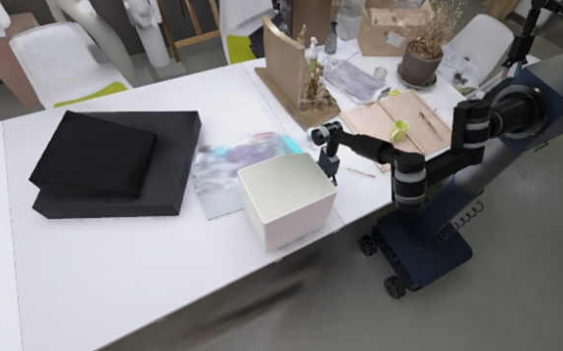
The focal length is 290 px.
Give the depth of the dark plant pot at (424, 51) relative to the camera. Reply in plain English.
Around 1.75 metres.
Give the depth of the bronze sculpture at (291, 95) relative to the camera. Reply in plain English.
Around 1.65 metres.
Give the depth of the point at (310, 88) relative to the camera. Reply in plain English.
Around 1.64 metres.
Give the depth of the point at (172, 197) relative to the camera. Reply in plain English.
Around 1.26 metres.
Give the depth of the large black flat box at (182, 148) relative to the camera. Reply in plain English.
Around 1.41 metres.
Give the depth of the white chair at (485, 71) relative to the camera. Reply in plain English.
Around 2.30 metres.
Which one is more distant from the lens: the grey sheet at (360, 89) or the point at (504, 140)? Reply in plain English.
The grey sheet at (360, 89) lies farther out.
